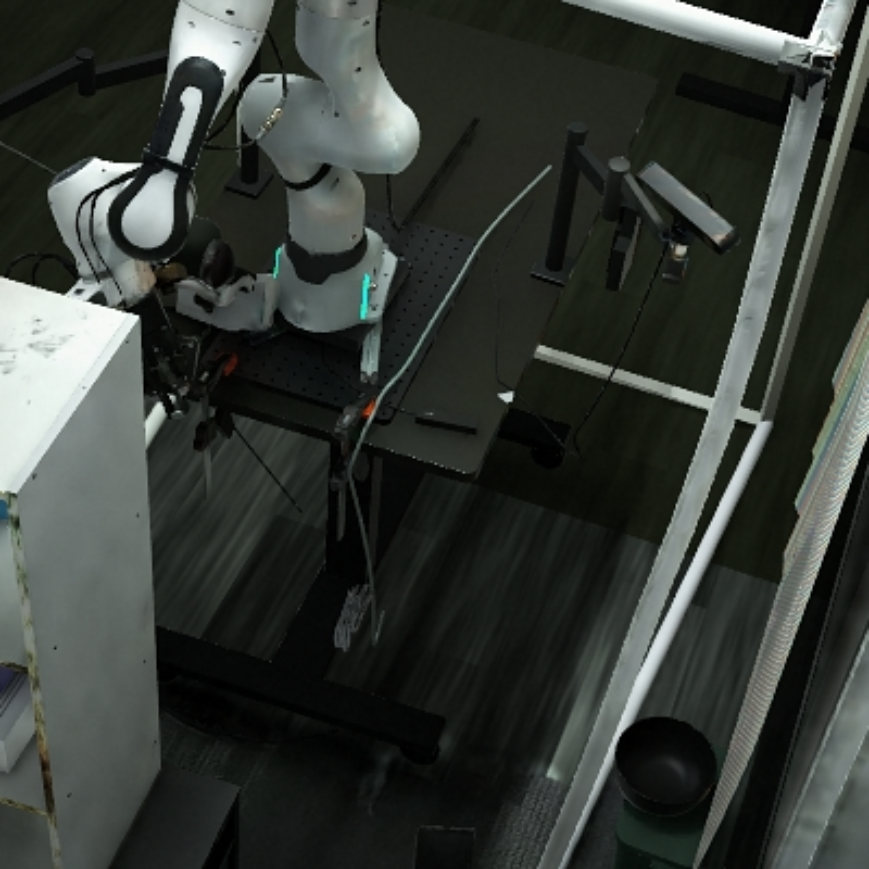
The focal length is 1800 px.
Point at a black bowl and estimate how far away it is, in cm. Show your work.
Position in the image: (663, 748)
Edges: (612, 766), (716, 766)
Size in the image = 716 - 612 = 104 px
True size ≈ 19.2 cm
Depth = focal length * true size / size in the image = 1800 * 19.2 / 104 = 332.3 cm
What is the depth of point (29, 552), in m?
1.927
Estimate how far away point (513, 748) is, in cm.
339.1
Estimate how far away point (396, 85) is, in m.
3.296
